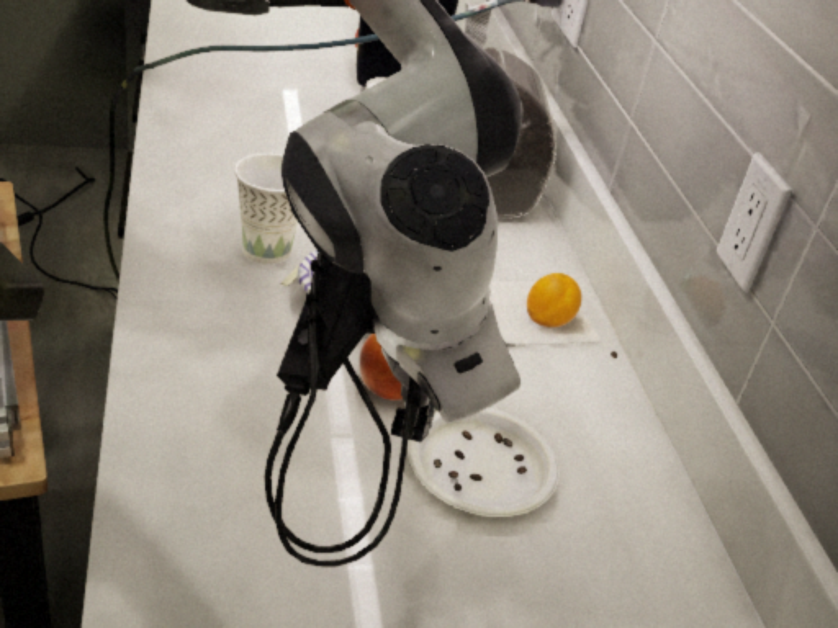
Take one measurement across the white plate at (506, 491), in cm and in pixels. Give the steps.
Actual size ≈ 15.1 cm
Endpoints: (409, 462), (558, 462)
Apparent size = 558 - 409 = 149 px
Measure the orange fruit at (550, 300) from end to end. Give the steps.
Actual size ≈ 6.5 cm
Endpoints: (527, 300), (582, 300)
Apparent size = 582 - 527 = 55 px
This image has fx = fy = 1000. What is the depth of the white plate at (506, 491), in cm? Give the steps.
Distance = focal length * actual size / apparent size = 1000 * 15.1 / 149 = 101.3 cm
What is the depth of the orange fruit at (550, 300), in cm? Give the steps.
Distance = focal length * actual size / apparent size = 1000 * 6.5 / 55 = 118.2 cm
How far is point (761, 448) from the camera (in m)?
0.937
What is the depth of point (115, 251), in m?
2.679
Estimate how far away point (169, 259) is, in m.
1.208
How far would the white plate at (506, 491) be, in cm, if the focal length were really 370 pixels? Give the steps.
Distance = focal length * actual size / apparent size = 370 * 15.1 / 149 = 37.5 cm
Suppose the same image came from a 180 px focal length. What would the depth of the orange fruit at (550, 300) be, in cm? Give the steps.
Distance = focal length * actual size / apparent size = 180 * 6.5 / 55 = 21.3 cm
